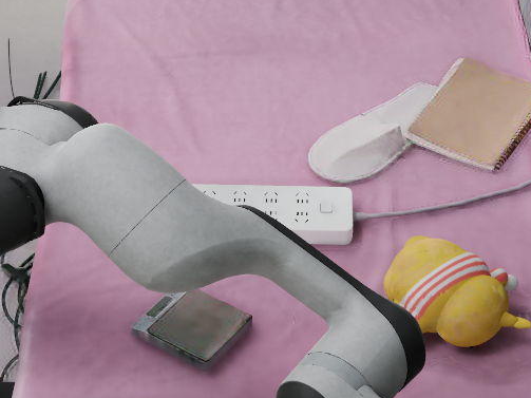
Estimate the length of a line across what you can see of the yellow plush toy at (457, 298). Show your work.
Actual span ≈ 17.4 cm
Edge pixels: (391, 263), (512, 327)
Apparent span = √((512 - 391)² + (327 - 263)²) = 137 px
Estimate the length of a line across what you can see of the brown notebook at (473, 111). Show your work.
Actual span ≈ 15.4 cm
Edge pixels: (432, 95), (526, 133)
Apparent span = √((526 - 432)² + (133 - 95)²) = 101 px
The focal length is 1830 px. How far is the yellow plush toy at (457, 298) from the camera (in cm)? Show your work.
Distance from the camera = focal length × actual span / apparent span = 1830 × 17.4 / 137 = 232.4 cm
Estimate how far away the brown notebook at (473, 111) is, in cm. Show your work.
Distance from the camera = focal length × actual span / apparent span = 1830 × 15.4 / 101 = 279.0 cm
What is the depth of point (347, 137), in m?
2.630
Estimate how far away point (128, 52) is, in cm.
279.9
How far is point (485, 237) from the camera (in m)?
2.509
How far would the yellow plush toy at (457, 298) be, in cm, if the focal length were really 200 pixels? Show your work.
Distance from the camera = focal length × actual span / apparent span = 200 × 17.4 / 137 = 25.4 cm
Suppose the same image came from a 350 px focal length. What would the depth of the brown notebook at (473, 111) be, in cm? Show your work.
Distance from the camera = focal length × actual span / apparent span = 350 × 15.4 / 101 = 53.4 cm
